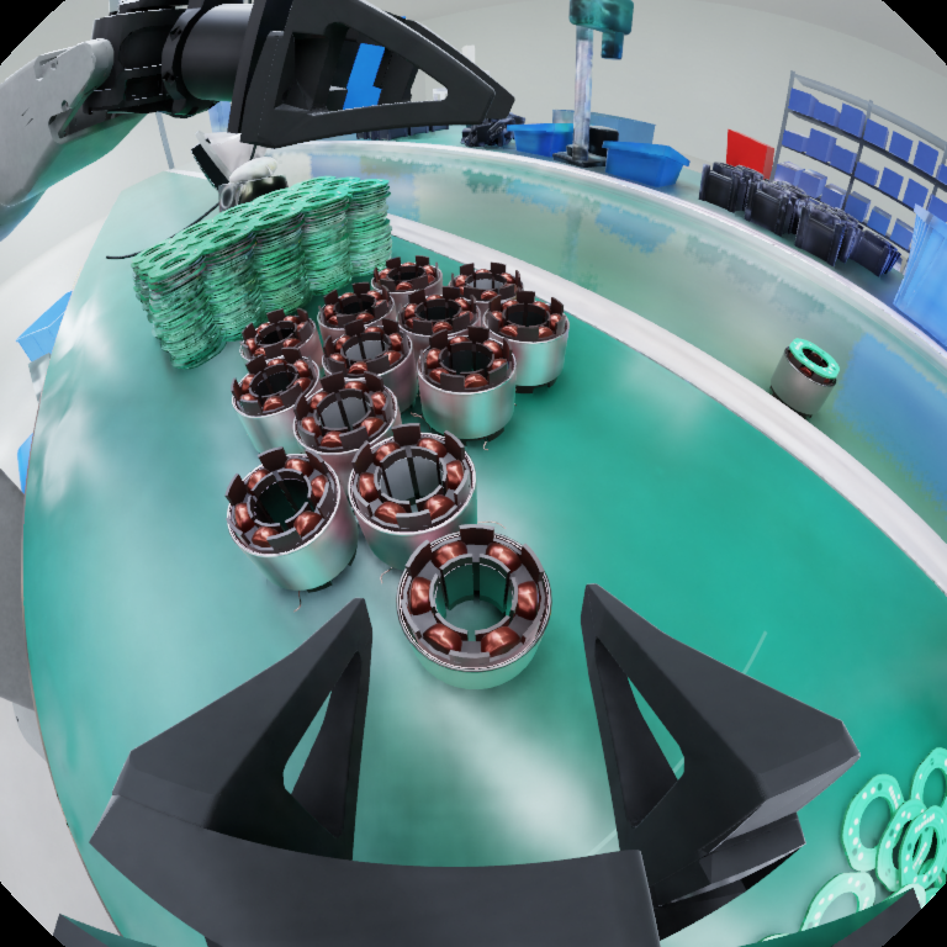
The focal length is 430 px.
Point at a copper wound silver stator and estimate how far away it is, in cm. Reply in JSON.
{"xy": [502, 651], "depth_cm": 11.0}
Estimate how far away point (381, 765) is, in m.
0.12
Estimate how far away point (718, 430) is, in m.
0.21
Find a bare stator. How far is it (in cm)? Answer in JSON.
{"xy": [281, 509], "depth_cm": 16.0}
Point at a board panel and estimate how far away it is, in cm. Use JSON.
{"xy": [291, 191], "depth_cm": 29.7}
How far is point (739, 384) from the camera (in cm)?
23.3
